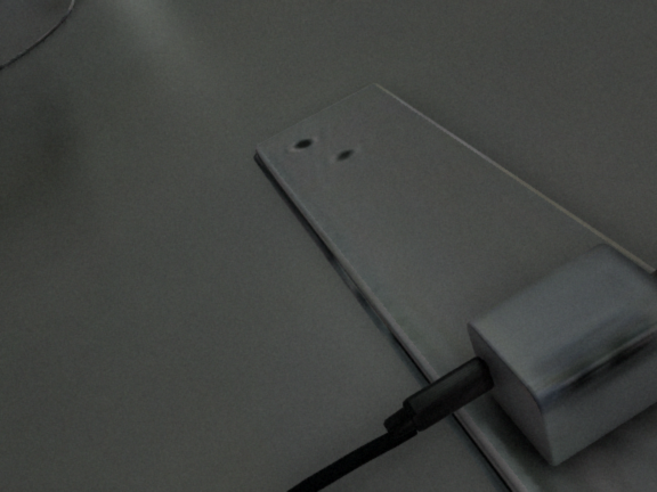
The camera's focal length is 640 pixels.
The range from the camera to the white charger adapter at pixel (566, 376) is 151 millimetres.
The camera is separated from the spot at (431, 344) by 216 millimetres.
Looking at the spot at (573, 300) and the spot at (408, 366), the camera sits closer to the spot at (573, 300).
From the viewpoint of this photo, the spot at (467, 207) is 263 millimetres away.
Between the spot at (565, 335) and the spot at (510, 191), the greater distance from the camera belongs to the spot at (510, 191).
